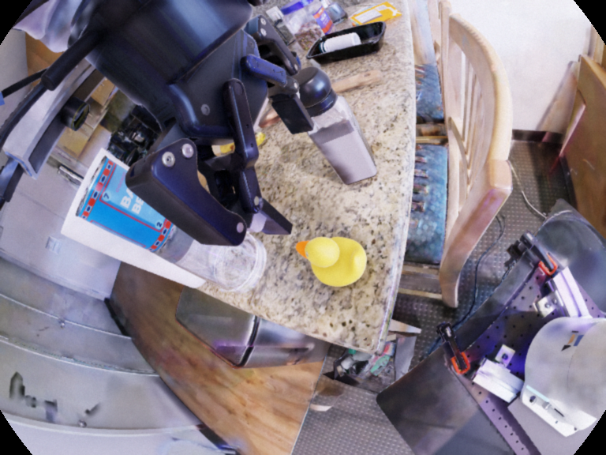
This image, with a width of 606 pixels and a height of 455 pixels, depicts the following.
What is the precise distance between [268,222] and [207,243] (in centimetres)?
4.2

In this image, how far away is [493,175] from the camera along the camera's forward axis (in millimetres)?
181

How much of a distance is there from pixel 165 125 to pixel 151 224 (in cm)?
18.4

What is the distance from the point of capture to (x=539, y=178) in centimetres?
88.3

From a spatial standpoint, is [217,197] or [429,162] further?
[429,162]

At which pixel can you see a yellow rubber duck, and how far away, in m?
[334, 265], 0.282 m

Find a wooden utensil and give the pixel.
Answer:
(368, 77)

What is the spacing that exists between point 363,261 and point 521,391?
1.212 feet

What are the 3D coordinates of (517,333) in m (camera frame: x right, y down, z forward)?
(0.388, 0.192, 0.289)

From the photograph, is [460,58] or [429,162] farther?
[429,162]

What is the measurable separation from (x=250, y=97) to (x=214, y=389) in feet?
6.29

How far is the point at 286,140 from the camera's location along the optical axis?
0.49 meters

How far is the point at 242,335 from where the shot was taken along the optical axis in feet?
2.37

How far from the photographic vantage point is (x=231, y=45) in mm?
99

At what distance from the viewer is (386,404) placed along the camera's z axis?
0.37 meters

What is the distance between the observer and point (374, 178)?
1.104ft

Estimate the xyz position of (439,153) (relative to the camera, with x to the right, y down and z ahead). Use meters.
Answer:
(0.426, -0.230, 0.652)

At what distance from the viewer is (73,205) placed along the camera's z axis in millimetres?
221

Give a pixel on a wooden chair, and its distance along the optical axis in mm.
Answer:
(454, 188), 610 mm

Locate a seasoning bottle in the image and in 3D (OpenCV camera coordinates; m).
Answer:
(334, 122), at (0.036, -0.117, 0.253)

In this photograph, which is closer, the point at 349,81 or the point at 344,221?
the point at 344,221
